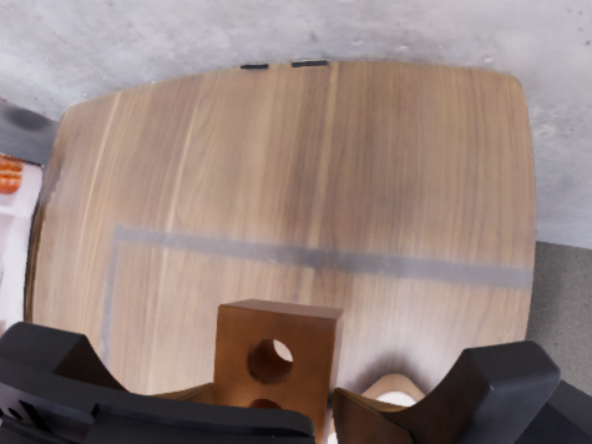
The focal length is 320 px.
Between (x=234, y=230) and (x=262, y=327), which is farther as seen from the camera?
(x=234, y=230)

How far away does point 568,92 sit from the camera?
262 millimetres

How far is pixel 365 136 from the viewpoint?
31.2 cm

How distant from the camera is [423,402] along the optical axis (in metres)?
0.060

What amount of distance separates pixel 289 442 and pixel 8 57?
1.970ft

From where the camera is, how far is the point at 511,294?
0.807 ft

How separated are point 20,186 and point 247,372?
473 mm

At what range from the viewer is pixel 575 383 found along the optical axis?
804mm

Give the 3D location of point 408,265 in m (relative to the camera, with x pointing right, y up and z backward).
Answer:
(0.102, -0.038, -0.279)

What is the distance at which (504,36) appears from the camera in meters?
0.230

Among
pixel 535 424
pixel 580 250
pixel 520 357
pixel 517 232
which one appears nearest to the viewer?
pixel 520 357

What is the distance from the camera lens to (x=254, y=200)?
13.10 inches

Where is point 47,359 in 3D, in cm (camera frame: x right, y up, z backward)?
(-4.0, -2.2, -3.8)

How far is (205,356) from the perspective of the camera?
31.6 centimetres

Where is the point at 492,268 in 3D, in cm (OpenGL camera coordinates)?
(18.1, -4.0, -25.6)

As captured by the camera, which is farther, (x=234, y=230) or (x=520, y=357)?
(x=234, y=230)

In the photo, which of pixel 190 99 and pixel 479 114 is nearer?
pixel 479 114

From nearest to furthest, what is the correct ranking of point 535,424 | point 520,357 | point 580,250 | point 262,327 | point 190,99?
1. point 520,357
2. point 262,327
3. point 190,99
4. point 535,424
5. point 580,250

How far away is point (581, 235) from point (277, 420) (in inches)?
46.22

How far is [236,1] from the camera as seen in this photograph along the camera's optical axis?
259mm

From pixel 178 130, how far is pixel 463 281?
364 mm

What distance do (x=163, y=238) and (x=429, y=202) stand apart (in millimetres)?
292

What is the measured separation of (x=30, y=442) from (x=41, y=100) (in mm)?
695
